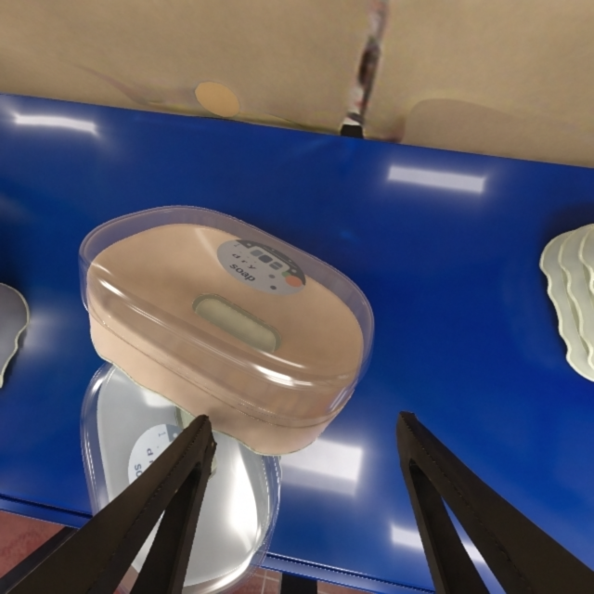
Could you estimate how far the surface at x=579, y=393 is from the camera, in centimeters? 21.2 centimeters.
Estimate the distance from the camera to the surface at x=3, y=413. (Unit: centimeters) 22.9 centimeters.
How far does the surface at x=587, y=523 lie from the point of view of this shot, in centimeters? 20.1 centimeters.
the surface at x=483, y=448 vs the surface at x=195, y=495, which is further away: The surface at x=483, y=448.
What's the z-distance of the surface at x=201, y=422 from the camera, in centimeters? 8.7 centimeters.
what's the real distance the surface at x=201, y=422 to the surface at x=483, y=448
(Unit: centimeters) 24.5 centimeters.
